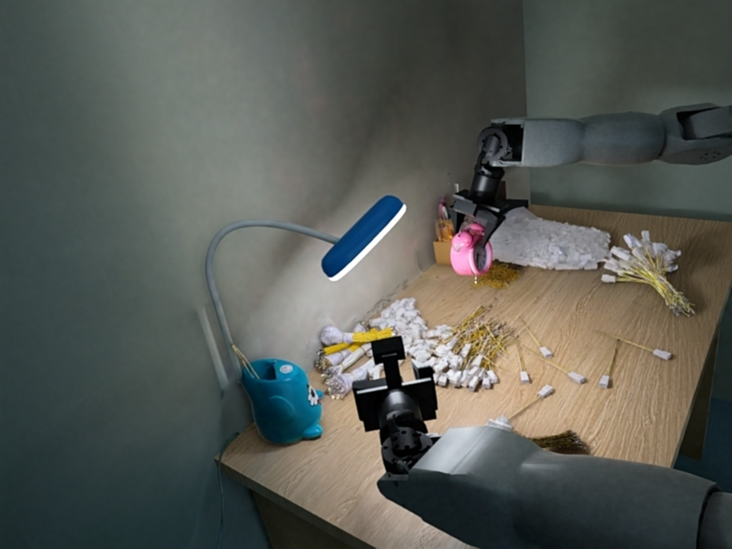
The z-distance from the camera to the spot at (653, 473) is 47.5 cm.
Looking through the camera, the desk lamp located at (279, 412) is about 97.7 cm away.
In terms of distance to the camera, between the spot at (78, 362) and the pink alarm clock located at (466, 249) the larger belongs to the pink alarm clock located at (466, 249).
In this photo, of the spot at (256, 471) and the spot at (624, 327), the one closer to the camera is the spot at (256, 471).
